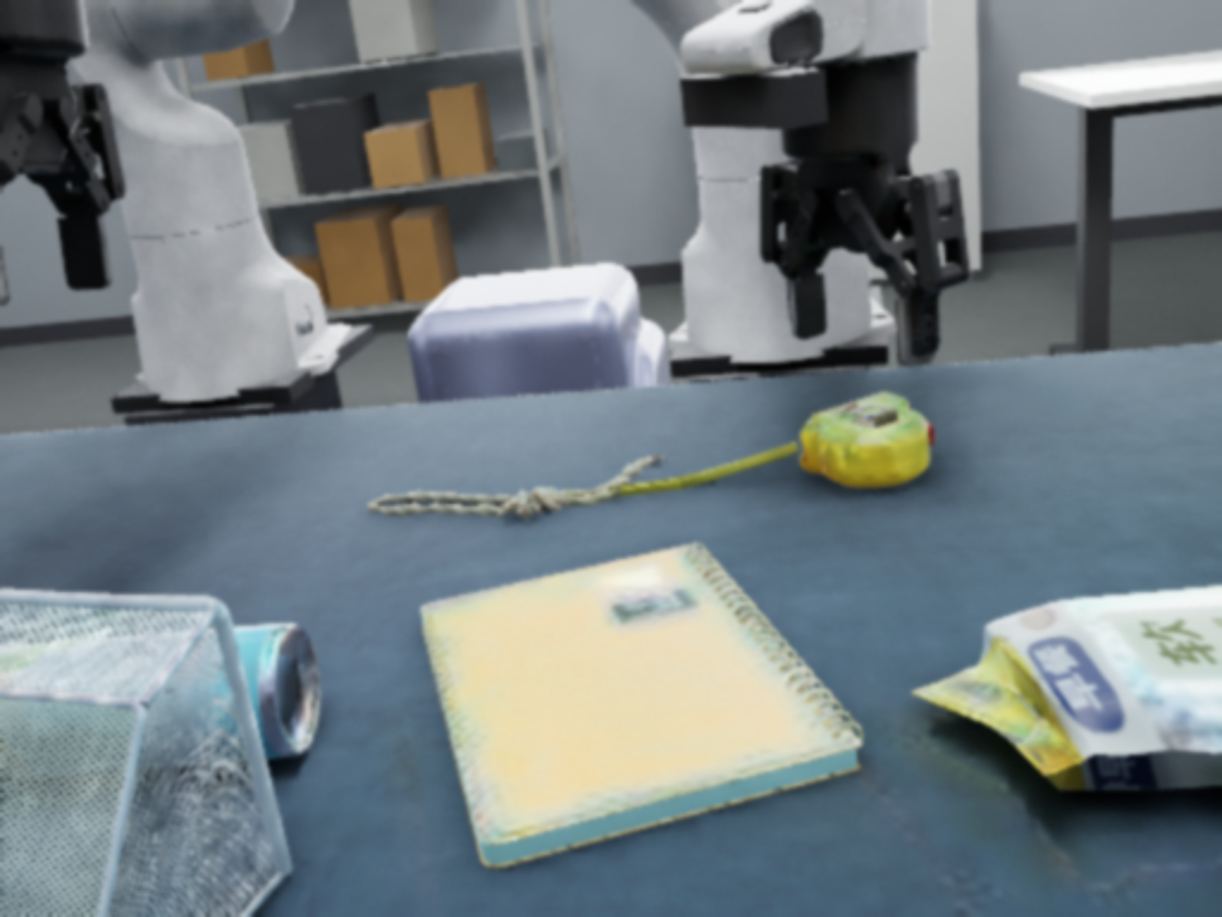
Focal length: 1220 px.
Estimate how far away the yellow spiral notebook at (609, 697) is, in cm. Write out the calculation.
True span ≈ 15.1 cm
Edges: (451, 738), (794, 650)
Apparent span = √((794 − 451)² + (738 − 650)²) = 354 px
Distance = focal length × true span / apparent span = 1220 × 15.1 / 354 = 52.0 cm
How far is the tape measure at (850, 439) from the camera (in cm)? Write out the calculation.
True span ≈ 8.1 cm
Edges: (800, 439), (934, 439)
Apparent span = 934 − 800 = 134 px
Distance = focal length × true span / apparent span = 1220 × 8.1 / 134 = 73.7 cm
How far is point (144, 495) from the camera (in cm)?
85.8
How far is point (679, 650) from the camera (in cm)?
54.0
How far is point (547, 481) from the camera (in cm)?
78.9
